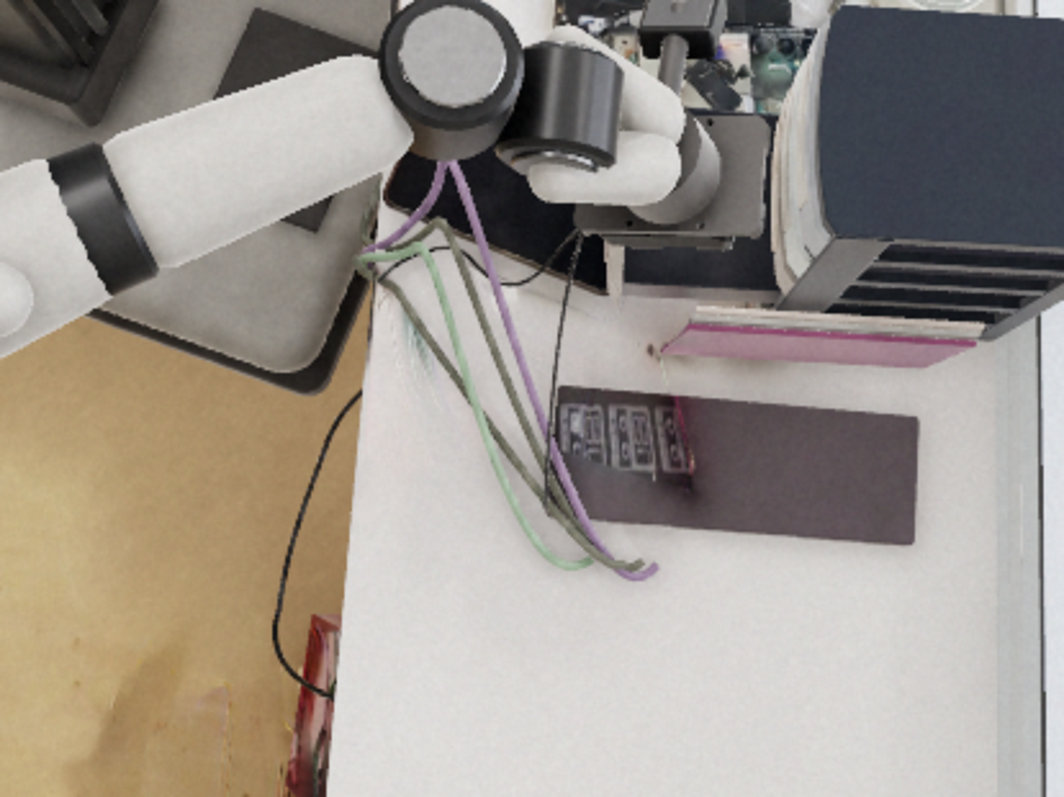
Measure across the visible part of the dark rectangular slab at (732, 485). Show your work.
True size ≈ 8.5 cm
Edge pixels: (729, 531), (740, 401)
Size in pixels = √((740 − 729)² + (531 − 401)²) = 130 px
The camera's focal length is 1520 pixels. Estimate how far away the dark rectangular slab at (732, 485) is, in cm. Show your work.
Distance = focal length × true size / size in pixels = 1520 × 8.5 / 130 = 99.4 cm
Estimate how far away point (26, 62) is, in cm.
143.9
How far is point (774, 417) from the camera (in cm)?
99.6
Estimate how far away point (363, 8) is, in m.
1.572
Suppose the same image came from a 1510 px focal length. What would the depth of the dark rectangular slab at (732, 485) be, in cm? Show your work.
Distance = focal length × true size / size in pixels = 1510 × 8.5 / 130 = 98.7 cm
